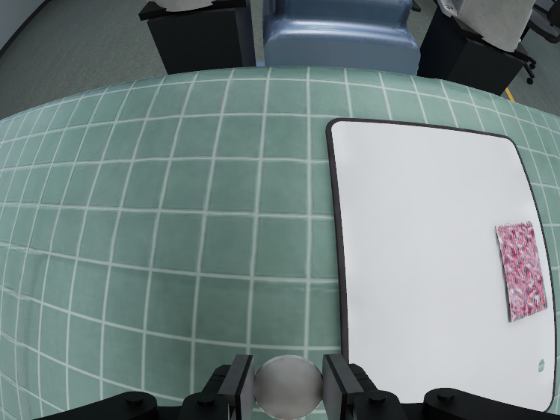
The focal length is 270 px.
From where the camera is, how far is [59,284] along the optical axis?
7.07 inches

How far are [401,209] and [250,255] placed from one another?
0.387 ft

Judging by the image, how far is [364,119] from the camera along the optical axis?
22.7 cm

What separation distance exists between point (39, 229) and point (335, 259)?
278mm

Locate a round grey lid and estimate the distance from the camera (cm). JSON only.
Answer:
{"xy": [300, 393], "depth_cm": 9.3}

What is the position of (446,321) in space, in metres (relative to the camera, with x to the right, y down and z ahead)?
(0.122, 0.082, 0.165)

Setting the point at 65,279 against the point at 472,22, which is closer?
the point at 65,279

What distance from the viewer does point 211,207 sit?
20.3 cm

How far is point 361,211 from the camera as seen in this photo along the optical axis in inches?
7.75

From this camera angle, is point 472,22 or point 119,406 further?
point 472,22

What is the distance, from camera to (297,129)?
22.7cm

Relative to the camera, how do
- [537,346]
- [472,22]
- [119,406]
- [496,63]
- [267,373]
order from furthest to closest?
[496,63] > [472,22] > [537,346] > [267,373] > [119,406]

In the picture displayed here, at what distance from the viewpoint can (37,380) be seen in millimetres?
144

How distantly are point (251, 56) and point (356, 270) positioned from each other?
48.5 centimetres

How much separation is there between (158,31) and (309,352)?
46.1 cm

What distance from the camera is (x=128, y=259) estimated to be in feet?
0.62

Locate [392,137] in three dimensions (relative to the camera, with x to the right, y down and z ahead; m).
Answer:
(0.099, -0.063, 0.221)

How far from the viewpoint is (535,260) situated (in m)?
0.17
